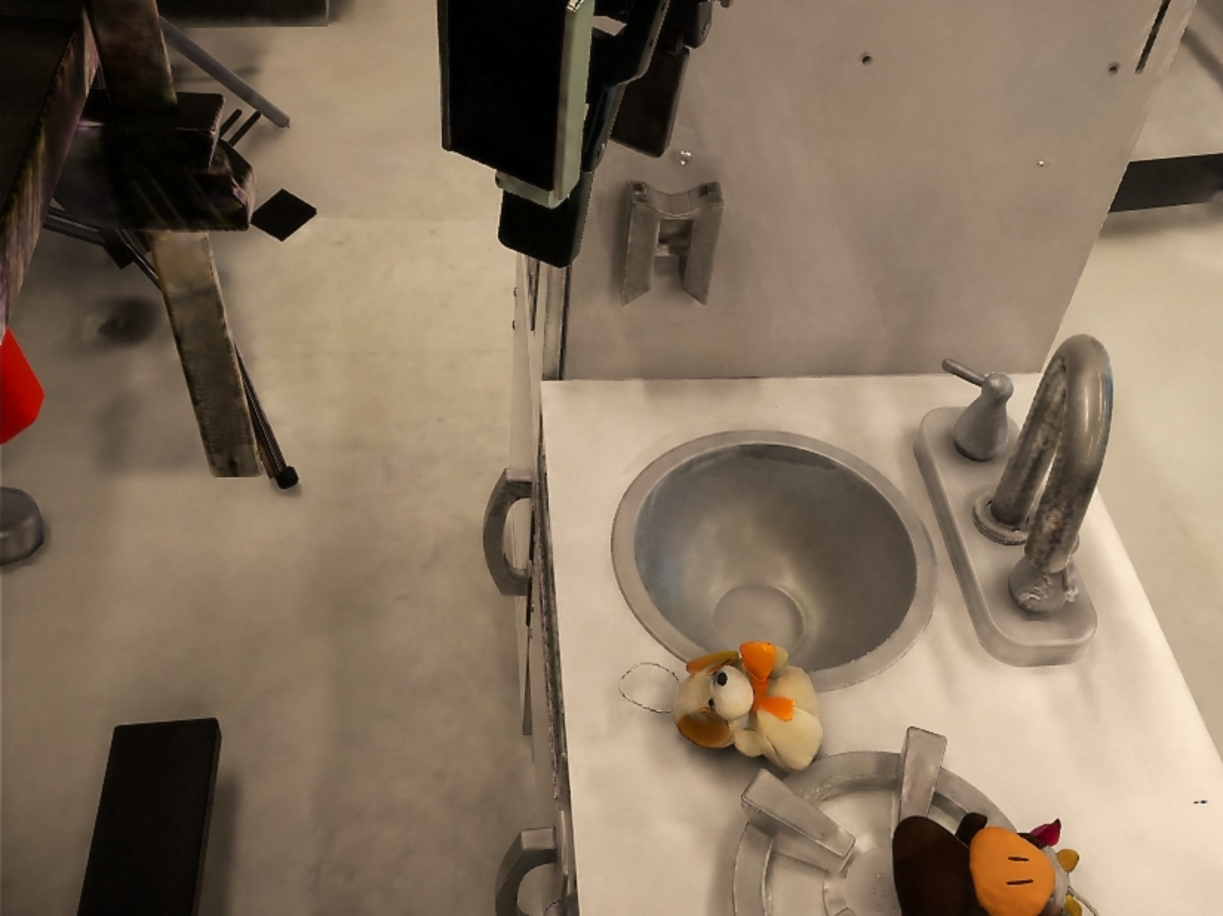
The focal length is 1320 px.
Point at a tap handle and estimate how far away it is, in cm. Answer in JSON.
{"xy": [980, 437], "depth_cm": 69.7}
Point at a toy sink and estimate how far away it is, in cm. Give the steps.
Location: (749, 500)
Edges: (613, 519), (938, 592)
Size in pixels = √((938 − 613)² + (592 − 519)²) = 333 px
Real size ≈ 16.7 cm
Distance = focal length × real size ÷ size in pixels = 1320 × 16.7 ÷ 333 = 66.2 cm
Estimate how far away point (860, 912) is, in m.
0.52
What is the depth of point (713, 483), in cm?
72.3
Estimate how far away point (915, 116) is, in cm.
64.8
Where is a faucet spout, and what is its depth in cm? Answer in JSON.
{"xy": [1066, 435], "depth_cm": 54.2}
